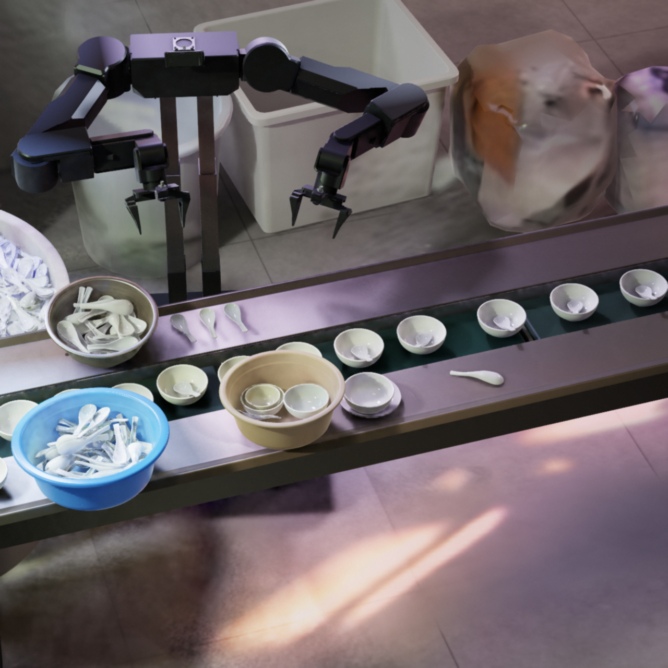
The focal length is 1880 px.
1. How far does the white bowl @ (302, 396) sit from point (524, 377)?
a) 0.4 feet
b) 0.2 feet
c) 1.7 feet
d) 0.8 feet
c)
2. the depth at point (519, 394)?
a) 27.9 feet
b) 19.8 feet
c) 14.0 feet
c)
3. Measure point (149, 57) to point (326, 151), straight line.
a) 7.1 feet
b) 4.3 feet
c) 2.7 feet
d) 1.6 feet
d)
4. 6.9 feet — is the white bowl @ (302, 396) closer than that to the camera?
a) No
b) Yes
a)
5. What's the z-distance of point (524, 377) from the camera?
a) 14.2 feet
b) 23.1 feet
a)
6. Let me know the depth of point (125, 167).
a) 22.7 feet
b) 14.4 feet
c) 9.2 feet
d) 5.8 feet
b)
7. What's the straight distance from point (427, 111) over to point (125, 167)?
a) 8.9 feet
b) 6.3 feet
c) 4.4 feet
b)
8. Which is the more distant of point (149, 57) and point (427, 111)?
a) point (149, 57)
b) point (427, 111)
b)
